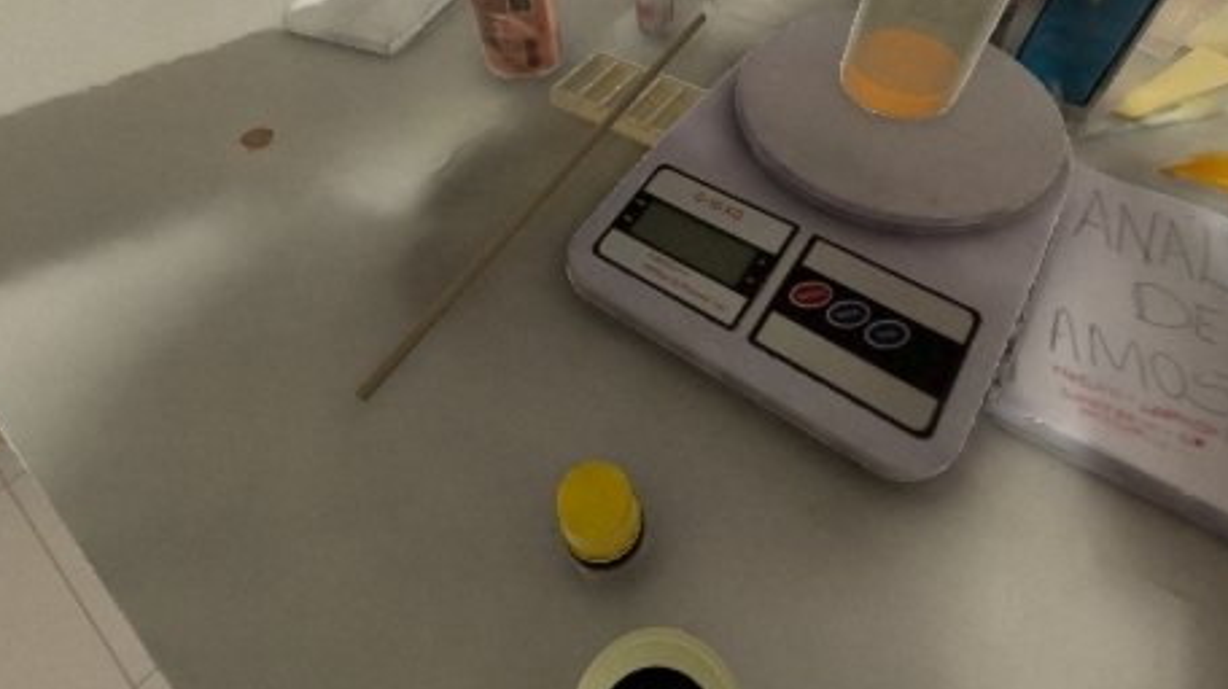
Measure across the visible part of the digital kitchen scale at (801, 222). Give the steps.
Actual size ≈ 16.6 cm
Opposite edges: (687, 111), (1020, 310)
Size in the image = √((1020 - 687)² + (310 - 111)²) = 388 px
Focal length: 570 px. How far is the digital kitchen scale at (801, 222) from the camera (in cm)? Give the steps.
Depth = focal length · actual size / size in the image = 570 · 16.6 / 388 = 24.4 cm
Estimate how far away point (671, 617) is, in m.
0.176
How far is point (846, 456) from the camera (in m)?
0.205
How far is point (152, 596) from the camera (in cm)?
18.0
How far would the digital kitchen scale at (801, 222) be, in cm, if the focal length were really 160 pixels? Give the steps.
Depth = focal length · actual size / size in the image = 160 · 16.6 / 388 = 6.8 cm
